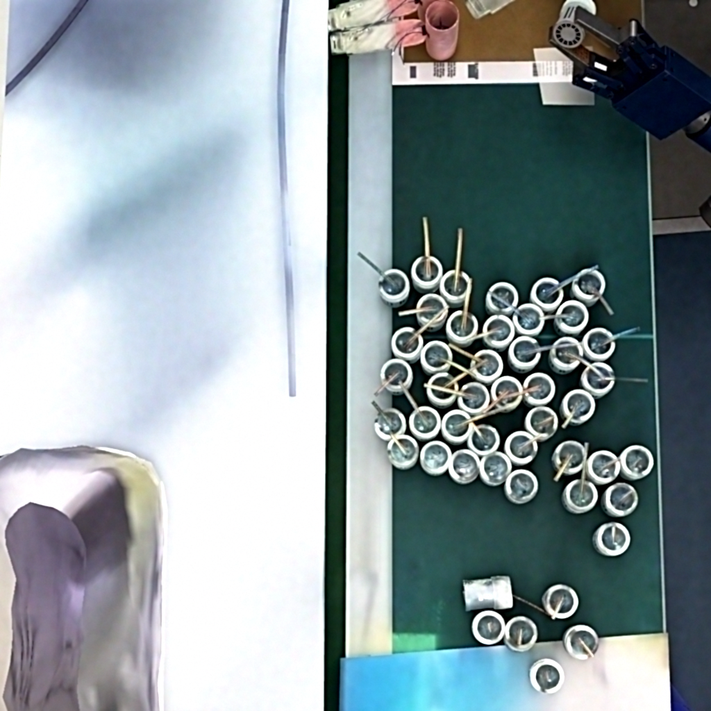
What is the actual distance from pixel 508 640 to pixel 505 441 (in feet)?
0.76

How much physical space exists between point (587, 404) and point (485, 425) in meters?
0.12

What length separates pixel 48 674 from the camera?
3.352 ft

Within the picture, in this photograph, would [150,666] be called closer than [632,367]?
Yes

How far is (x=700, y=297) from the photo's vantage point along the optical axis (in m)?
2.44

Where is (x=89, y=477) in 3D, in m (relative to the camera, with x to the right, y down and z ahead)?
(-0.203, 0.093, 1.052)

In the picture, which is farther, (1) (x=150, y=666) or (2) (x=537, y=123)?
(2) (x=537, y=123)

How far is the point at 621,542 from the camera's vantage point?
60.75 inches

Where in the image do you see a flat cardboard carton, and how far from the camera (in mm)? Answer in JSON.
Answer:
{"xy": [423, 74], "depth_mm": 1690}

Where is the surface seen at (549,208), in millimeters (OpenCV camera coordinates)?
(233, -176, 1654)

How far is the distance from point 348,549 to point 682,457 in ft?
3.22

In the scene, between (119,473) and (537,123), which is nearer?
(119,473)

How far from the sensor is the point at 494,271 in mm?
1644

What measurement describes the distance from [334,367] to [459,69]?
399mm

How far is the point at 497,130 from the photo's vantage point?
1.67 m

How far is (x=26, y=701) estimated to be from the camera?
1024 millimetres

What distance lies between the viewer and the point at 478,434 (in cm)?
155.0

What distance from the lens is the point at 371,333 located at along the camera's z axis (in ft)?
5.37
